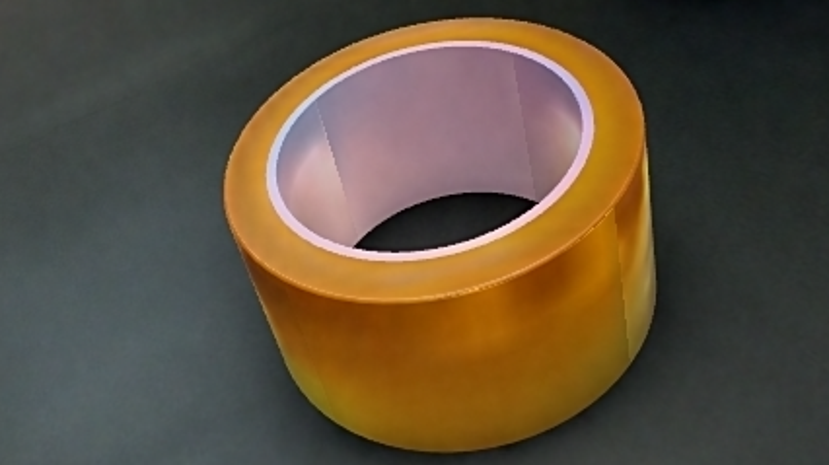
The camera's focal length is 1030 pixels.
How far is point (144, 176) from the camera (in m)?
0.35
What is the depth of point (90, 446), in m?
0.27
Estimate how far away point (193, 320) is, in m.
0.29
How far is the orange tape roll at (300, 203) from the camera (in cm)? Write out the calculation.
True span ≈ 11.2 cm
Edge pixels: (423, 23), (456, 451)
Span in pixels = √((456 − 423)² + (451 − 23)²) = 429 px
Distance from the camera = focal length × true span / span in pixels = 1030 × 11.2 / 429 = 26.9 cm
